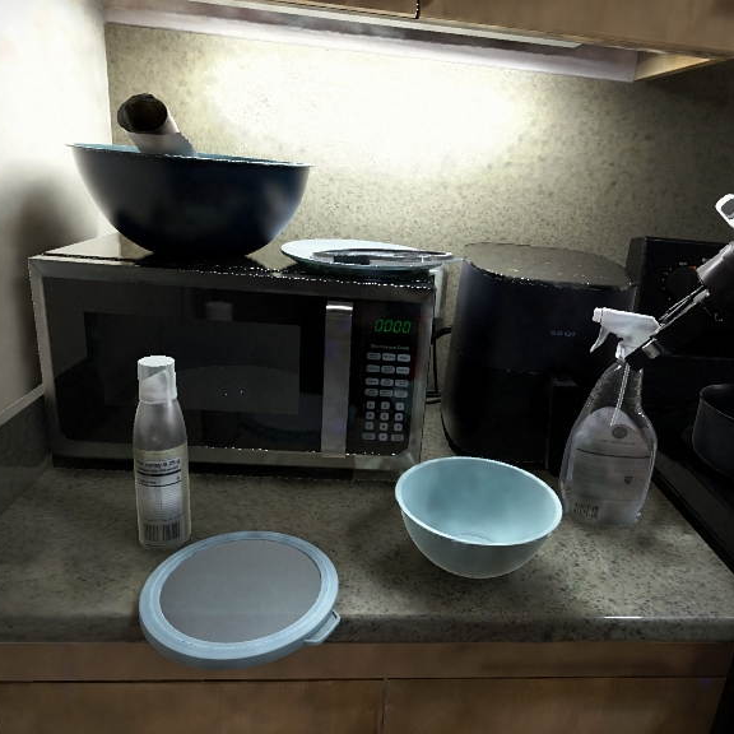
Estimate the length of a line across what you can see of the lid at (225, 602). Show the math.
Physical size ≈ 18.2 cm
Edge pixels: (140, 620), (337, 580)
Size in pixels = √((337 − 140)² + (620 − 580)²) = 201 px
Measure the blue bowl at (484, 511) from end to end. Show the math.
Physical size ≈ 16.9 cm
Edge pixels: (402, 517), (561, 517)
Size in pixels = 561 − 402 = 159 px
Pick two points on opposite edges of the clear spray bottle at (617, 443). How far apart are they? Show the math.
Physical size ≈ 10.9 cm
Edge pixels: (569, 434), (656, 451)
Size in pixels = √((656 − 569)² + (451 − 434)²) = 89 px
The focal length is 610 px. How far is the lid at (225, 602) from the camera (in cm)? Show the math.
Distance = focal length × physical size / size in pixels = 610 × 18.2 / 201 = 55.2 cm
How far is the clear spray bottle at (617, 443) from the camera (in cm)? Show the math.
Distance = focal length × physical size / size in pixels = 610 × 10.9 / 89 = 74.7 cm
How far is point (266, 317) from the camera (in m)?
0.742
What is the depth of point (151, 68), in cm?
95.7
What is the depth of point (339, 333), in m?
0.716
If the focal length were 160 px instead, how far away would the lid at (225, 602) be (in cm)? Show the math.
Distance = focal length × physical size / size in pixels = 160 × 18.2 / 201 = 14.5 cm
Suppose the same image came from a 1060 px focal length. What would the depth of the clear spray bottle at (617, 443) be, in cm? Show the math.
Distance = focal length × physical size / size in pixels = 1060 × 10.9 / 89 = 129.8 cm
